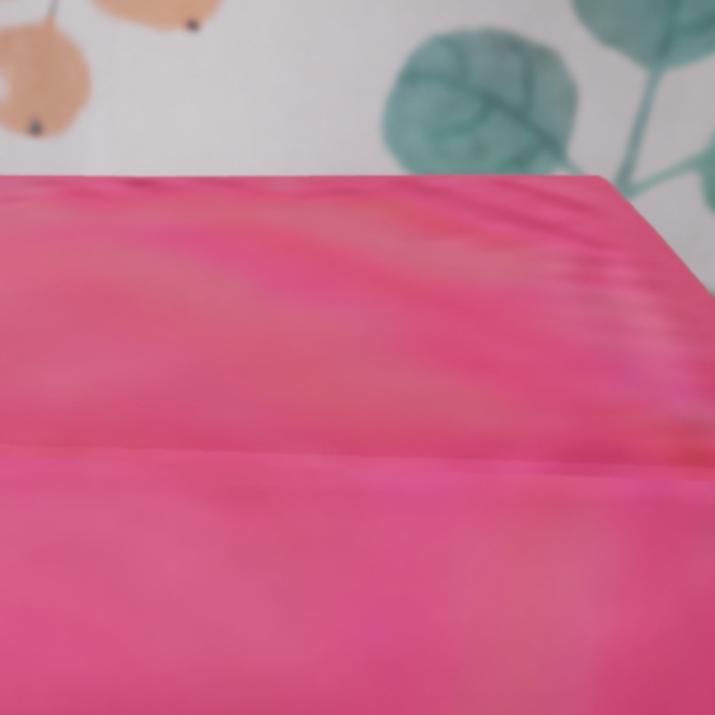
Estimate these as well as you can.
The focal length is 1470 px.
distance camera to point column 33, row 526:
9.9 centimetres
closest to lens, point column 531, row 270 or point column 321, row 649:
point column 321, row 649
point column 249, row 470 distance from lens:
9.8 centimetres
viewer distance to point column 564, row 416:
10.6 centimetres
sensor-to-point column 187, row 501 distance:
9.9 centimetres
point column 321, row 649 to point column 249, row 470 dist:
1.5 centimetres
